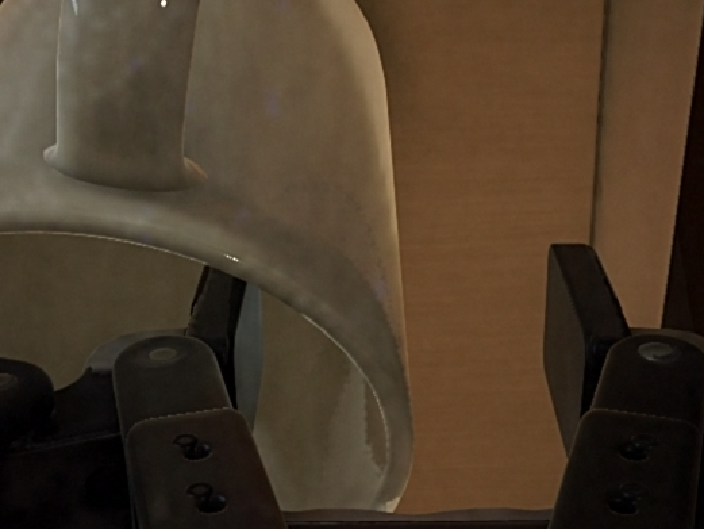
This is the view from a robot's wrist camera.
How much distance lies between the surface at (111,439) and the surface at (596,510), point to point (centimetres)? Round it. Approximately 6cm.
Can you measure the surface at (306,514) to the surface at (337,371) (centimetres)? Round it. Approximately 10cm.
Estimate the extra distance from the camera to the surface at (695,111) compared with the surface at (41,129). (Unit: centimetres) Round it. Approximately 47cm.
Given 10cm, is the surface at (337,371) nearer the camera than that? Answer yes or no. No.
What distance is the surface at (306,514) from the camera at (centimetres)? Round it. Approximately 11cm.
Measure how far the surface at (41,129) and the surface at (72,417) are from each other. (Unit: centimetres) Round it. Approximately 4cm.
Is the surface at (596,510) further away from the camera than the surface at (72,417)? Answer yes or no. No.
